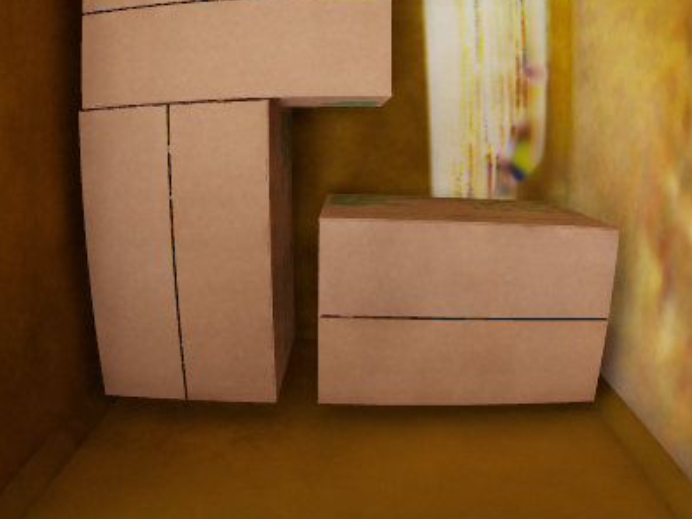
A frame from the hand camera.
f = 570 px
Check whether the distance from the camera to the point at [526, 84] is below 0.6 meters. yes
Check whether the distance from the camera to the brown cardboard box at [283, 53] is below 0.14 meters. no
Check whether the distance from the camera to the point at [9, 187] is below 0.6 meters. yes
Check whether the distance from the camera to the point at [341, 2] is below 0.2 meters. no
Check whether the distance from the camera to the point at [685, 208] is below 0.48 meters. yes
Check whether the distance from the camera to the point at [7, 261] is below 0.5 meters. yes
